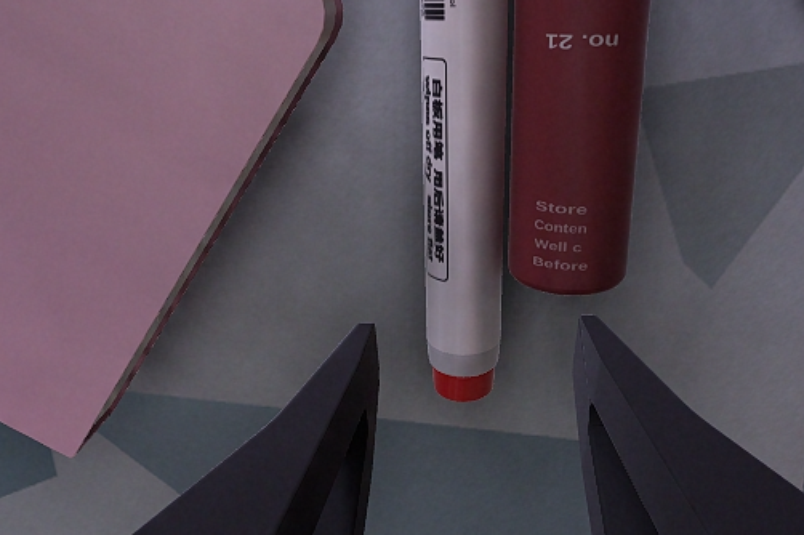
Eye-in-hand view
<question>Within 0.01 meters, is the end effector aimed at the red white marker at 465,197?
A) Yes
B) No</question>
<answer>B</answer>
<question>distance from camera to the red white marker at 465,197?
A) 0.245 meters
B) 0.521 meters
C) 0.115 meters
D) 1.110 meters</question>
<answer>C</answer>
<question>is the dark red cylinder tube at 582,162 on the gripper's right side
A) No
B) Yes</question>
<answer>B</answer>
<question>How far back from the lens is the dark red cylinder tube at 582,162?
A) 0.186 meters
B) 0.060 meters
C) 0.106 meters</question>
<answer>C</answer>
